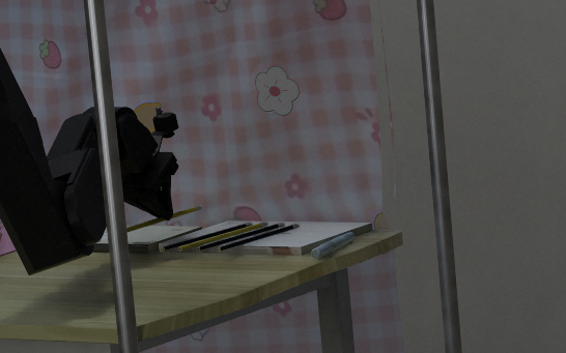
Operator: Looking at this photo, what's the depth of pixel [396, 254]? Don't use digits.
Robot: five hundred seventy-eight centimetres
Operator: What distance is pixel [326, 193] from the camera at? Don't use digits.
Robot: three hundred ninety centimetres
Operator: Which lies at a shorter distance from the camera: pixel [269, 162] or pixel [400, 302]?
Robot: pixel [269, 162]
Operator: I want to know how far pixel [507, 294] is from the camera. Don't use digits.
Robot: five hundred sixty-six centimetres
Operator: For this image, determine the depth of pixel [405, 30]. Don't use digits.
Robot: five hundred sixty-eight centimetres
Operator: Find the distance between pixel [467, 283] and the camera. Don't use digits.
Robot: five hundred seventy-one centimetres
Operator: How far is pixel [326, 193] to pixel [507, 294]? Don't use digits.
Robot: one hundred eighty-two centimetres
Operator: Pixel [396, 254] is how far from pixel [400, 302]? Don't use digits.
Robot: eleven centimetres
